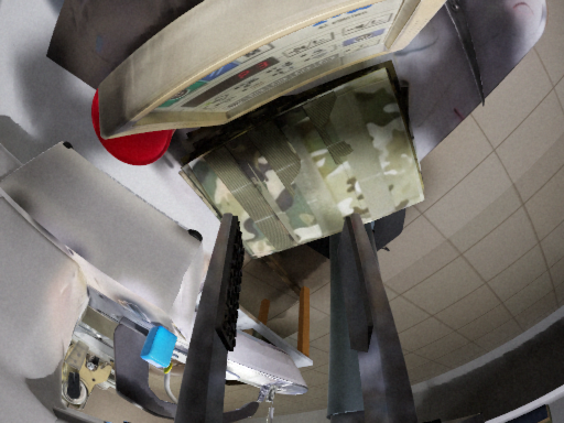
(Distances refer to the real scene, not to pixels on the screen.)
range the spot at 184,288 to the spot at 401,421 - 271mm
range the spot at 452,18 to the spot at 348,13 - 154mm
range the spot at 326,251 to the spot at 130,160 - 1116mm
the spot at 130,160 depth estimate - 197mm
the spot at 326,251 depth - 1236mm
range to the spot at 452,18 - 148mm
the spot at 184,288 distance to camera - 281mm
